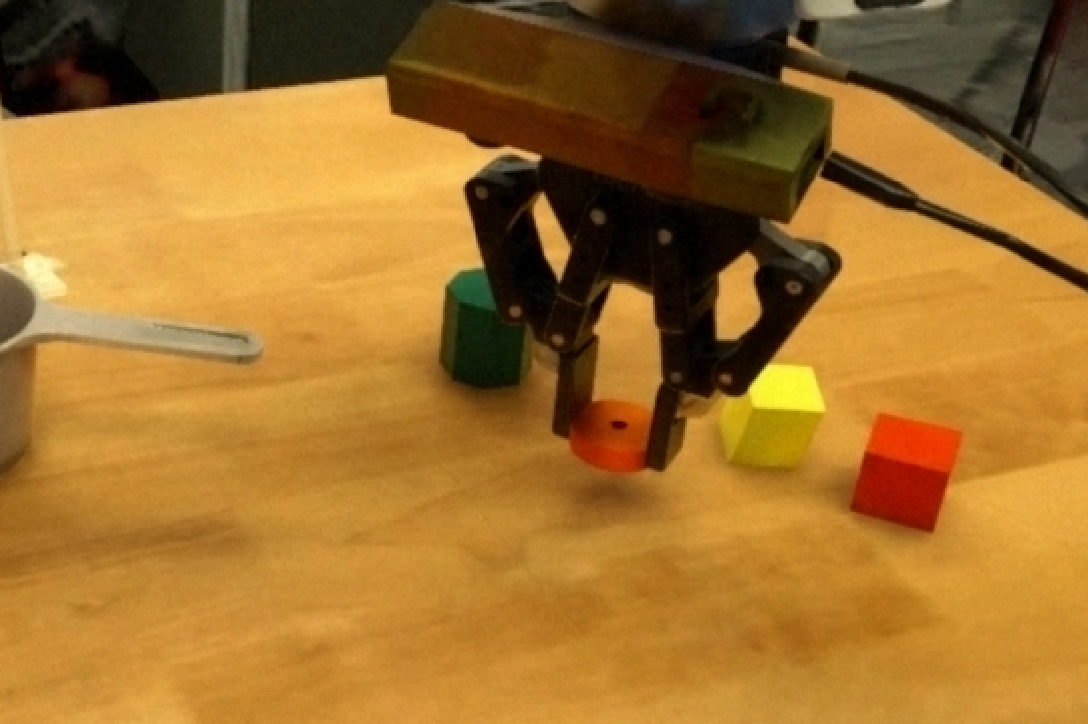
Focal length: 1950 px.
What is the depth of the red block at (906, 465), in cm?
76.1
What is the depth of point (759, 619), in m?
0.687
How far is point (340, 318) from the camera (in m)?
0.862
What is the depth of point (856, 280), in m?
0.914
